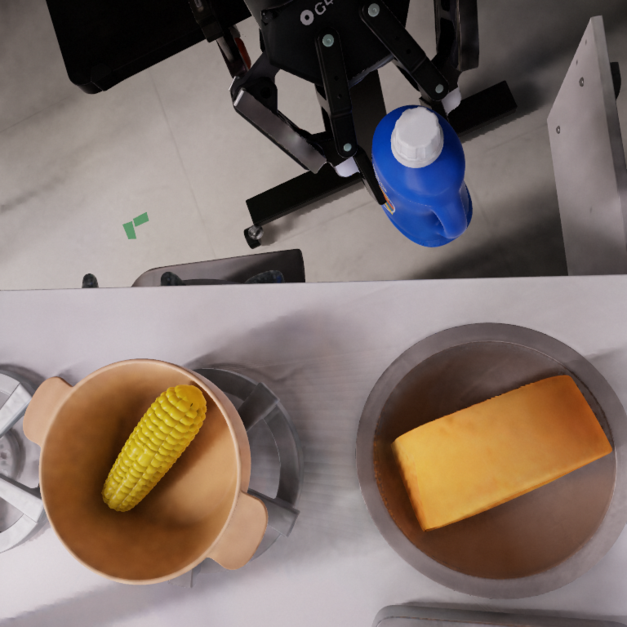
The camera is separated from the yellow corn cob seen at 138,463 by 0.33 metres.
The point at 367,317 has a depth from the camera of 0.37 metres.
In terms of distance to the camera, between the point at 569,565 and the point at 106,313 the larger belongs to the point at 106,313.
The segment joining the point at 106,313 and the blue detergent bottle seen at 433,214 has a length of 0.24 metres.
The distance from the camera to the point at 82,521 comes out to 0.33 metres.
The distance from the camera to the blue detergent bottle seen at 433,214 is 0.32 metres.
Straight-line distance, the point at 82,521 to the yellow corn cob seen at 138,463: 0.05 metres.
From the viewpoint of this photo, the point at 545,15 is 1.26 metres away.
